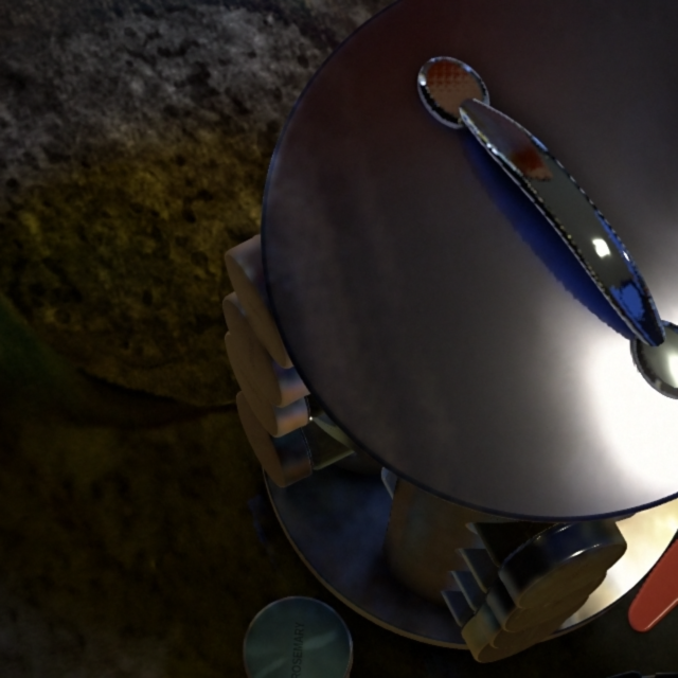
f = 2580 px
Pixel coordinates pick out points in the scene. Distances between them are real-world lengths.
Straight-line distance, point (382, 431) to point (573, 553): 0.105 m.
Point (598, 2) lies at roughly 0.839 m from the camera.
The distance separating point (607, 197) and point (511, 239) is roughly 0.034 m.
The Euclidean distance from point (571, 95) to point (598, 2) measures 0.036 m.
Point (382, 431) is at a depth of 0.805 m.
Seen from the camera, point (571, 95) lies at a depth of 0.826 m.
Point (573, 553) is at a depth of 0.874 m.
